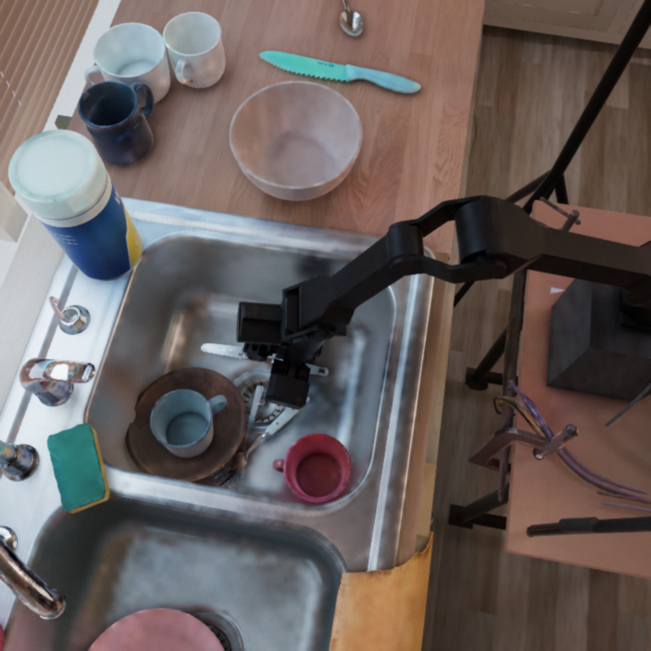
Q: How far away does the spot at pixel (443, 269) sit from the point where this was shot?
A. 97 centimetres
B. 68 centimetres
C. 199 centimetres
D. 139 centimetres
A: B
Q: Next, the distance between the orange towel at (374, 597) and the dark blue mug at (129, 142).
A. 73 centimetres
B. 127 centimetres
C. 24 centimetres
D. 42 centimetres
A: A
Q: What depth does the camera see the dark blue mug at (129, 142) at?
A. 266 centimetres
B. 98 centimetres
C. 60 centimetres
D. 162 centimetres
A: B
Q: Could you estimate how far the turquoise knife at (297, 66) is from the camera?
A. 53 centimetres
B. 110 centimetres
C. 229 centimetres
A: B
Q: I'd like to know which is nearer the camera: the orange towel at (374, 597) or the white mug at (122, 54).
A. the orange towel
B. the white mug
A: A
Q: Estimate the camera's range to the bowl at (273, 150).
A. 194 centimetres
B. 103 centimetres
C. 55 centimetres
A: B
